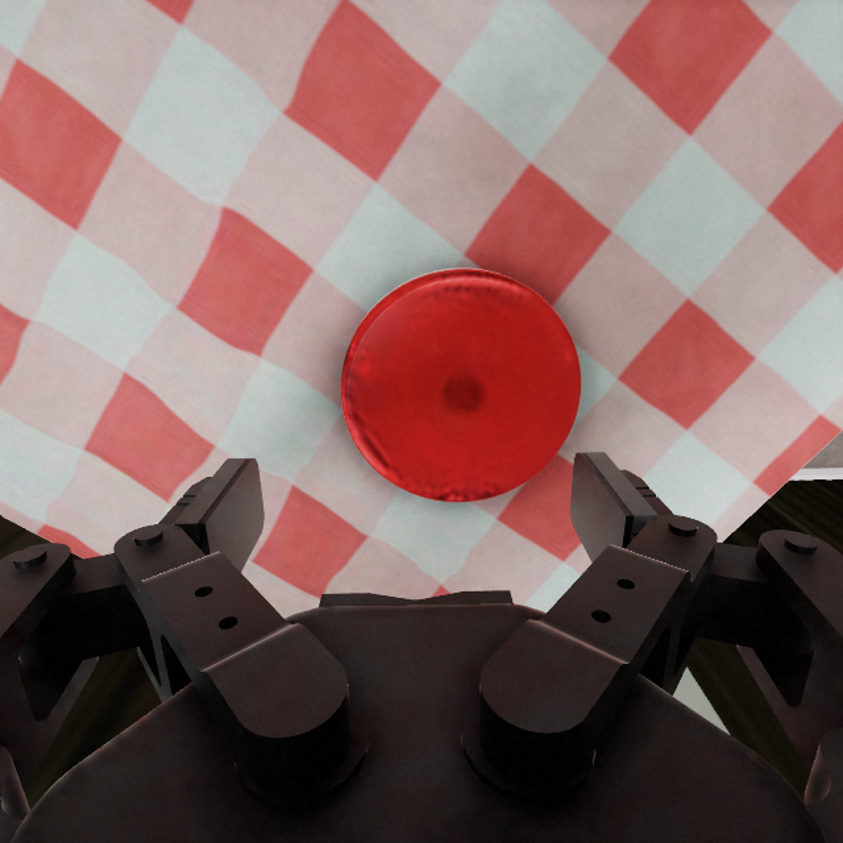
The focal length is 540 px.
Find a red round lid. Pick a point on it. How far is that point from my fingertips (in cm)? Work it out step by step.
Where the fingertips would meet: at (417, 478), depth ≈ 15.4 cm
Red round lid: at (501, 410), depth ≈ 21.8 cm
Forward = object depth − fingertip depth = 21.8 − 15.4 = 6.4 cm
Right of the fingertips ≈ 3.3 cm
Down from the fingertips ≈ -2.1 cm
Total distance = √(forward² + right² + down²) = √(6.4² + 3.3² + (-2.1)²) = 7.5 cm
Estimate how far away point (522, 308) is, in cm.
20.5
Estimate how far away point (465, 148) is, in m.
0.199
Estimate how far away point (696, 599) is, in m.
0.100
